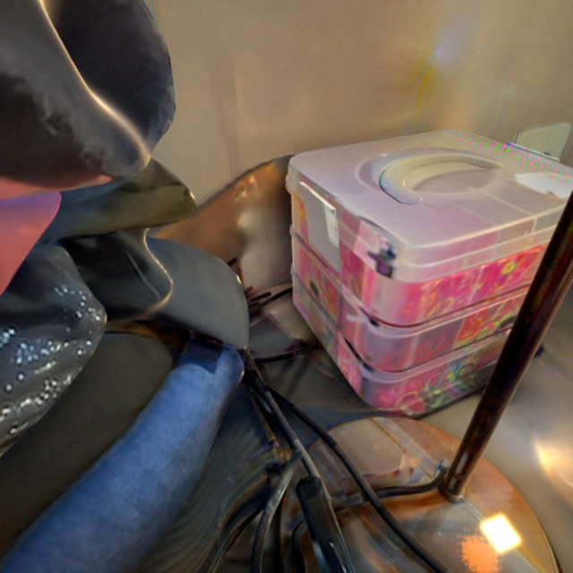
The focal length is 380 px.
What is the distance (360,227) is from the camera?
20.7 centimetres

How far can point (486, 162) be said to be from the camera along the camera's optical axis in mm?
264

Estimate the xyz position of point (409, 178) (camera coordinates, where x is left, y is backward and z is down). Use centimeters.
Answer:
(-8.1, -24.8, -7.1)

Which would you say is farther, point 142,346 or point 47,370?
point 142,346

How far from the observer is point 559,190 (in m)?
0.230

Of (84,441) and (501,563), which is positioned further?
(501,563)

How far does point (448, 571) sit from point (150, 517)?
13.9cm

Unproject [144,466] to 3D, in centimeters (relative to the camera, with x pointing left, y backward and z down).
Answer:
(5.8, -15.4, 7.3)

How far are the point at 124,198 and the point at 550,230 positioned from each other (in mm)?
226

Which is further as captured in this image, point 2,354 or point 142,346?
point 142,346

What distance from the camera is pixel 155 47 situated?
14.9 cm

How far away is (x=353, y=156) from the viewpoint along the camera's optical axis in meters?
0.283

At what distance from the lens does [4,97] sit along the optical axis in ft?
0.273

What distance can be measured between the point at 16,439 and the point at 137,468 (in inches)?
2.22

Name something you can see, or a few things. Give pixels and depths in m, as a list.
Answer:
- black cord (368, 490): 0.202 m
- rolled blue jeans (155, 462): 0.157 m

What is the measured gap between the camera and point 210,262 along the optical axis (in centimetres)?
21.8

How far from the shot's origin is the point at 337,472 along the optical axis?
0.748 feet

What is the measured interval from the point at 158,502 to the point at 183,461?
0.064 ft
